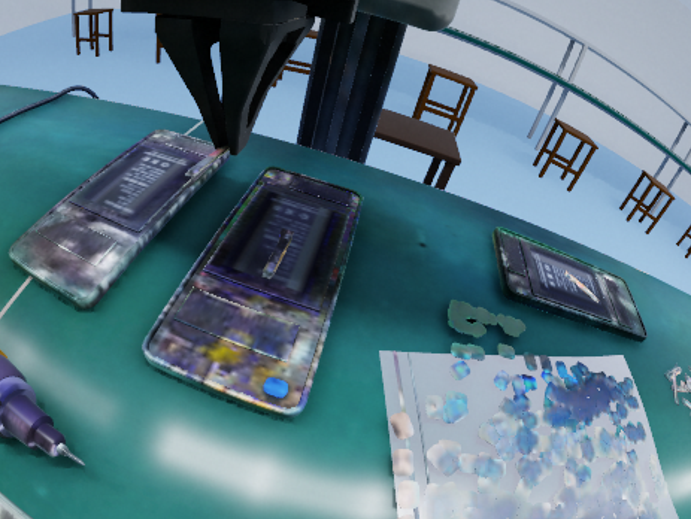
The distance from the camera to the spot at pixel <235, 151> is sixteen centimetres.
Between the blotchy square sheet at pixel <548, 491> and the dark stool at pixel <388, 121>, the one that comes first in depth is the blotchy square sheet.
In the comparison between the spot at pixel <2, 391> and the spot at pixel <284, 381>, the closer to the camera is the spot at pixel <2, 391>.
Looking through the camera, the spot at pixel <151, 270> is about sixteen centimetres away.
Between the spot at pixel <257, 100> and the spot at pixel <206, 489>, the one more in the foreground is the spot at pixel <206, 489>.
